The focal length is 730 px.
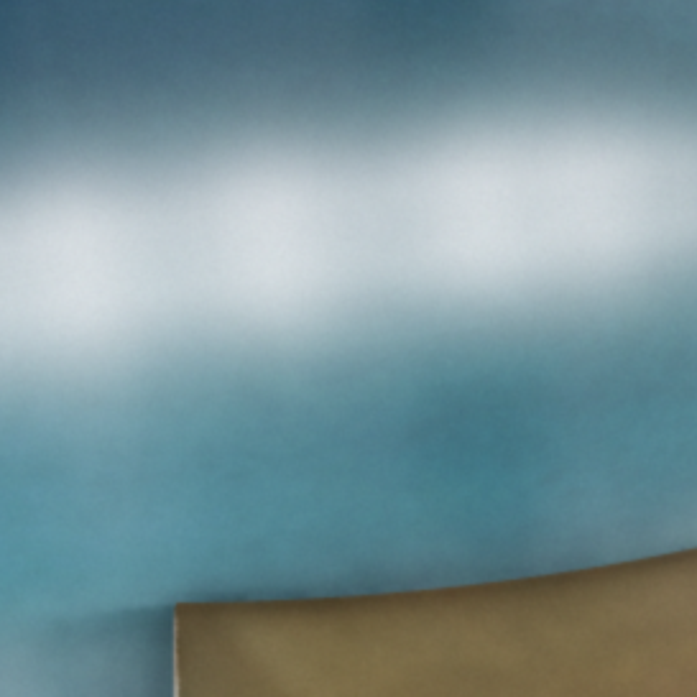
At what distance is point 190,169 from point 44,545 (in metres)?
0.078

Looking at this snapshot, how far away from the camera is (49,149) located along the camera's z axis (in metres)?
0.117

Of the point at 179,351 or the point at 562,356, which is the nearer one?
the point at 179,351

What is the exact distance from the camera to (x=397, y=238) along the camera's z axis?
13.6 centimetres

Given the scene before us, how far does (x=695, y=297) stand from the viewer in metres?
0.158

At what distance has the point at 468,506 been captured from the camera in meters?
0.151

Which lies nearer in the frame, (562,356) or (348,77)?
(348,77)

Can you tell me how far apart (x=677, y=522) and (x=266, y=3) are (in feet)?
0.495

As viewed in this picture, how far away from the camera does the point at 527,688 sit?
11.7cm

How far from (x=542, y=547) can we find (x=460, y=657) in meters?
0.041

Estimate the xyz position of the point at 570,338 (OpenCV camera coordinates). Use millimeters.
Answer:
(47, -2, 150)

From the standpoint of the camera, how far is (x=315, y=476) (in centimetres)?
14.1

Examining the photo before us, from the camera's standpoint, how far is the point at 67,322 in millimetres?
124

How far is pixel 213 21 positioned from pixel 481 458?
100mm

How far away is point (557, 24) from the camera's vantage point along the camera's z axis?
0.451 ft

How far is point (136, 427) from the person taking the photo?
131 mm

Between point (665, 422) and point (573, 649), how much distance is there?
0.059m

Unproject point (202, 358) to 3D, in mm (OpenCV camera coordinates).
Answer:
(-27, 2, 131)

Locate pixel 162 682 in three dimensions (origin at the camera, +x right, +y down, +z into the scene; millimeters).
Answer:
(-37, 73, 143)

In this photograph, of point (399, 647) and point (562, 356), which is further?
point (562, 356)

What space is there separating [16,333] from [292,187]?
0.057 m
